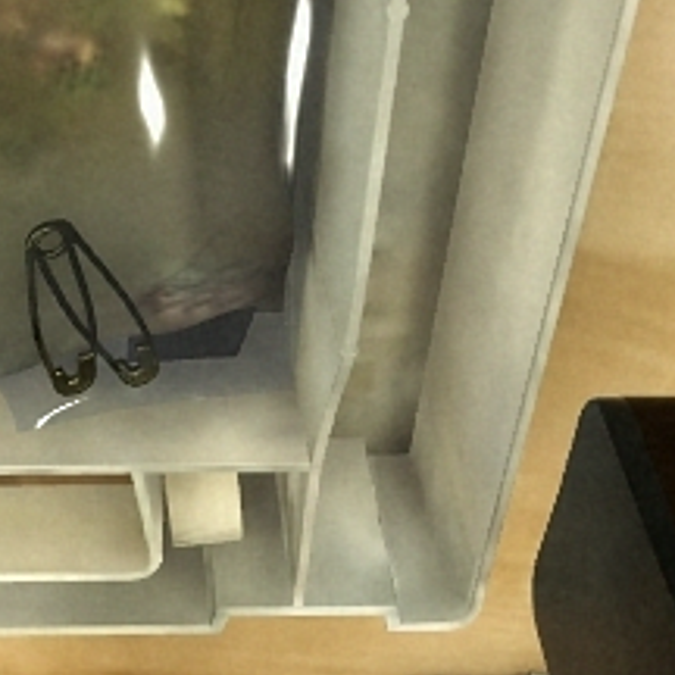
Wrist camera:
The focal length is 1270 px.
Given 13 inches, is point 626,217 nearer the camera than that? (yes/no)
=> Yes.
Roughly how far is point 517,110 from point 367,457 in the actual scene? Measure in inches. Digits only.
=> 3.3
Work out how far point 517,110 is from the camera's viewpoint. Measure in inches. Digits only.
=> 7.4
